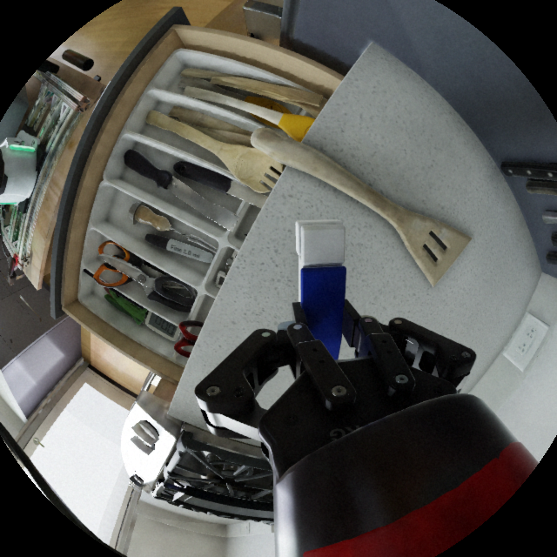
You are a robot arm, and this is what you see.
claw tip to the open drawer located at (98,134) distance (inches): 16.9
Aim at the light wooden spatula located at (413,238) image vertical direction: up
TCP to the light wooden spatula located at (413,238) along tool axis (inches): 2.5
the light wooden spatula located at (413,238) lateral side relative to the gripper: right
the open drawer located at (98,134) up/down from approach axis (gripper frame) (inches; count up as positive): 9.5
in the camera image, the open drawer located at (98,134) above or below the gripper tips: above
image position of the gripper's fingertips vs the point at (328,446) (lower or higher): higher
